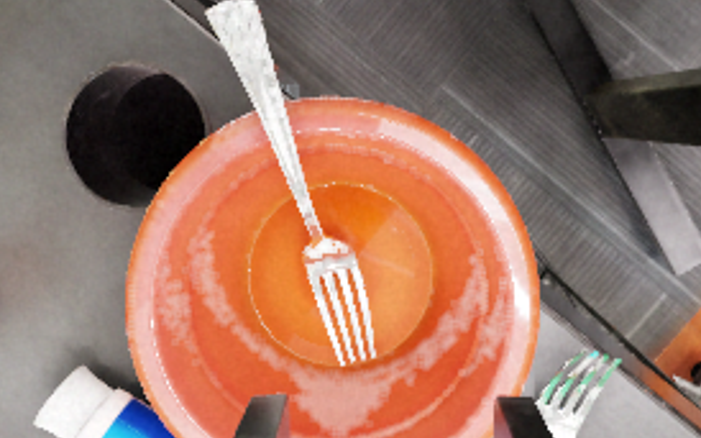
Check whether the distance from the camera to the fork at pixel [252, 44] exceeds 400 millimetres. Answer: no
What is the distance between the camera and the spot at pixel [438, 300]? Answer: 293 millimetres
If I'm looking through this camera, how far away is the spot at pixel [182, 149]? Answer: 344 millimetres
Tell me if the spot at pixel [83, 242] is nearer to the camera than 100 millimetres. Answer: no
